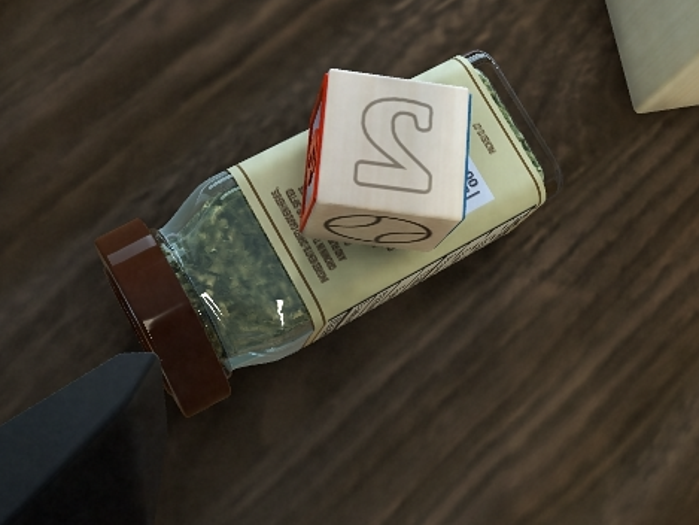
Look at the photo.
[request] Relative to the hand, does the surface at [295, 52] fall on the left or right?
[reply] It's left for the surface at [295, 52].
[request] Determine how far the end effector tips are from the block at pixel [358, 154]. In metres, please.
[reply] About 0.104 m from the block at pixel [358, 154].
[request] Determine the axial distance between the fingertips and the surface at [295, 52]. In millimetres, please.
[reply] About 193 mm along the axis.
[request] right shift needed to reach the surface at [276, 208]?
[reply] no
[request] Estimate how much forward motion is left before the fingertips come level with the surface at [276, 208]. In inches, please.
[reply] 4.8 in ahead.
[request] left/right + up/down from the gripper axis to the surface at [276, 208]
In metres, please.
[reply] Go 0.027 m left and 0.024 m down.
